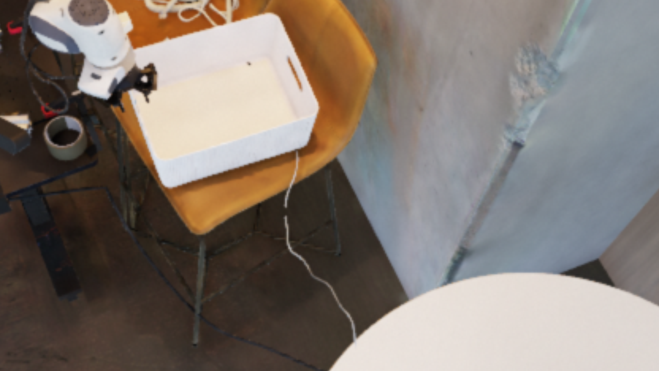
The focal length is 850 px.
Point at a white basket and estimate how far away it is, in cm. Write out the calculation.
Position in the image: (236, 114)
Edge pixels: (139, 122), (303, 72)
Span in the image = sqrt((303 - 139)^2 + (122 - 72)^2) = 171 px
Actual span ≈ 40.7 cm
Depth = focal length * actual span / span in the image = 850 * 40.7 / 171 = 202.3 cm
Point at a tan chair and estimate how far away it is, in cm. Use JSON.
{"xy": [339, 78], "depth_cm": 192.7}
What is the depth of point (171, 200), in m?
1.95
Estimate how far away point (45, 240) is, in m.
2.52
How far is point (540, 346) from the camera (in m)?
1.46
